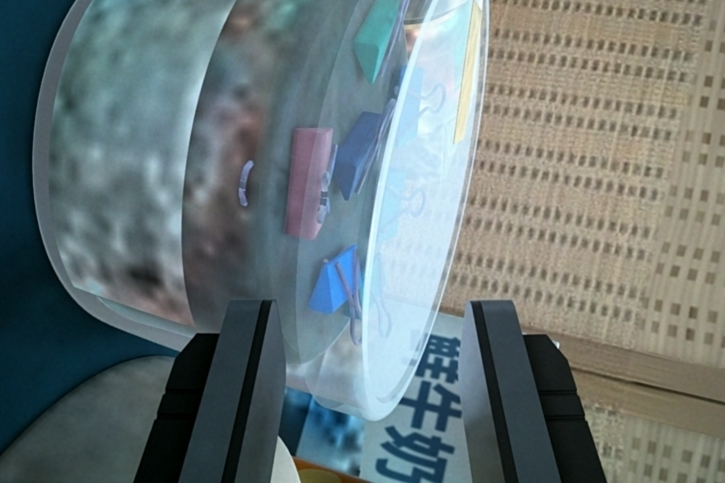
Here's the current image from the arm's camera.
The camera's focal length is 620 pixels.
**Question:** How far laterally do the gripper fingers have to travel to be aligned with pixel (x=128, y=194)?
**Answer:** The horizontal offset in the image from the tool tip to pixel (x=128, y=194) is 1.6 inches to the left.

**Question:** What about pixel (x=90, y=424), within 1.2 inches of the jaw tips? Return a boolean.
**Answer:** False

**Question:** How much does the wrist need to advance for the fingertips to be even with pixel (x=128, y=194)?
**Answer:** The forward offset of pixel (x=128, y=194) from the gripper's fingertips along the tool axis is 0.9 inches.

